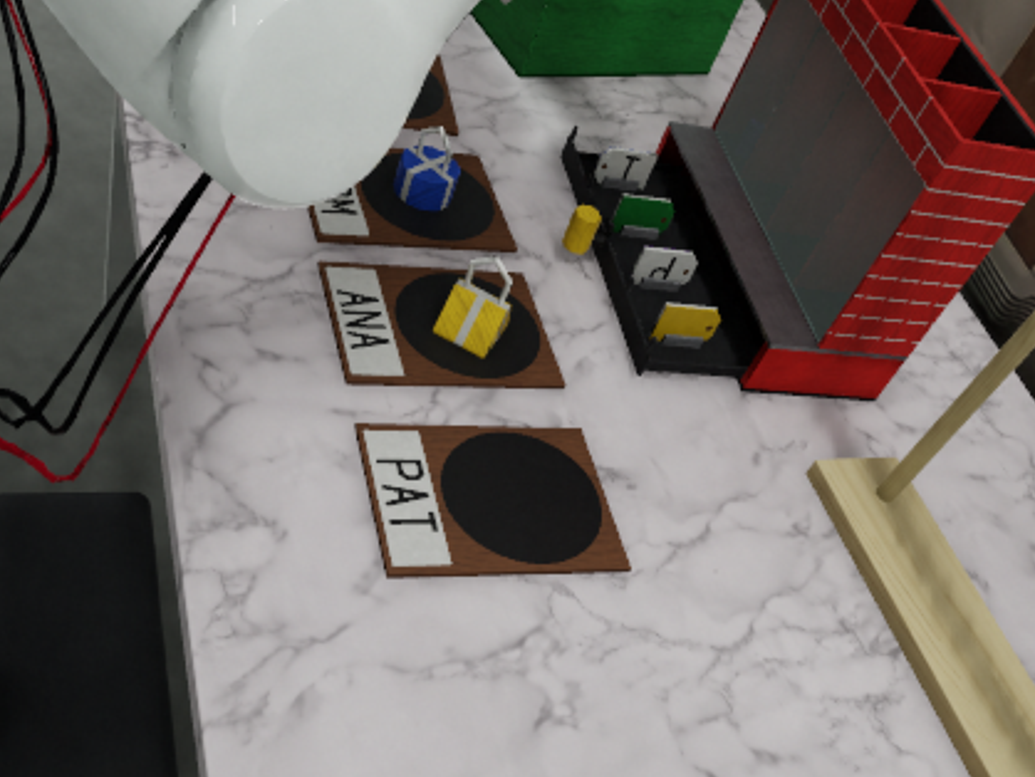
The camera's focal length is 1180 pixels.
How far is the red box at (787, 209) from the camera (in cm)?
80.4
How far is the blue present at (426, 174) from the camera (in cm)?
85.7
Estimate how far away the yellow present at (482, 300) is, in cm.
82.5
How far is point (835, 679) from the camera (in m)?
0.723
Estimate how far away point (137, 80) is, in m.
0.437
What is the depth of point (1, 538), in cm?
131.1
